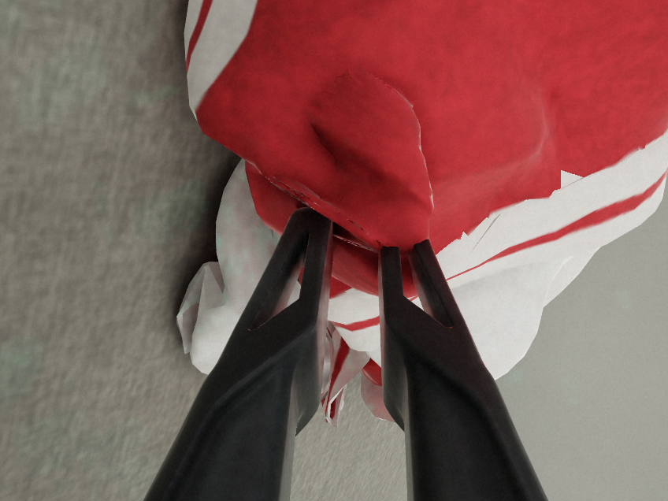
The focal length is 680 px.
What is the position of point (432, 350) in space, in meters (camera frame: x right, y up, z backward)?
(0.010, -0.010, -0.070)

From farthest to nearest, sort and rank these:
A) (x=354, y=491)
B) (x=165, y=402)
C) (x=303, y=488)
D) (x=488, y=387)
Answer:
(x=354, y=491)
(x=303, y=488)
(x=165, y=402)
(x=488, y=387)

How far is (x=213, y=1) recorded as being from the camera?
11.0cm

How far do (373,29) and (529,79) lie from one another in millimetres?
34

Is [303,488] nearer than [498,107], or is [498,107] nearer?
[498,107]

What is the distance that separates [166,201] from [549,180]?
2.98 inches

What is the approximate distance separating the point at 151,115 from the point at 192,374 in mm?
69

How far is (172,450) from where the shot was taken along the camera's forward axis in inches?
2.45

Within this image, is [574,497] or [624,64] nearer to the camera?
[624,64]

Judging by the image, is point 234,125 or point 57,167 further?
point 57,167

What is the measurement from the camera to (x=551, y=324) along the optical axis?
2.012ft

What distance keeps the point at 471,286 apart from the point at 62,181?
0.272ft

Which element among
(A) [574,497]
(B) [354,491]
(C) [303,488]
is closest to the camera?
(C) [303,488]

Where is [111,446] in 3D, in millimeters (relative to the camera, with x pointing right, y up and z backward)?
(-50, -44, -159)

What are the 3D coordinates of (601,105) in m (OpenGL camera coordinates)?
(0.052, 0.028, -0.128)

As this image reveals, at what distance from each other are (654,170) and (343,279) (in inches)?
3.23

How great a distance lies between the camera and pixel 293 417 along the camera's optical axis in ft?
0.244

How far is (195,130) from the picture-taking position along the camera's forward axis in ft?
0.446

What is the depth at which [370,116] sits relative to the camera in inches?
3.44

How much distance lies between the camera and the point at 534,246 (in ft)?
0.452

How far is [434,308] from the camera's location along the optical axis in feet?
0.263

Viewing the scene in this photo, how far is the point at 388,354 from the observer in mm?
76
